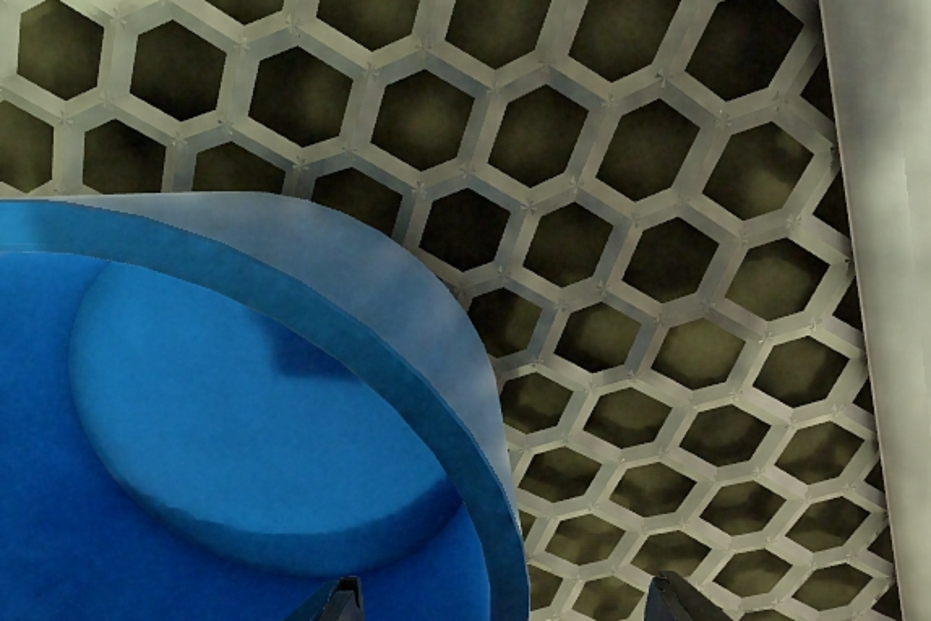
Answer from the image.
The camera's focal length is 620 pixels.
[INFO] the surface at x=7, y=25 forward distance from tips along the gripper's axis (centimetres): 5.9
[INFO] forward distance from the gripper tips along the gripper's axis to the surface at x=128, y=166 (centimetres): 8.6
[INFO] range to the surface at x=223, y=612 from gripper tips (centimetres): 8.6
[INFO] horizontal and vertical end effector correction for the surface at x=7, y=25 (centimetres): left: 8.8 / up: 8.2
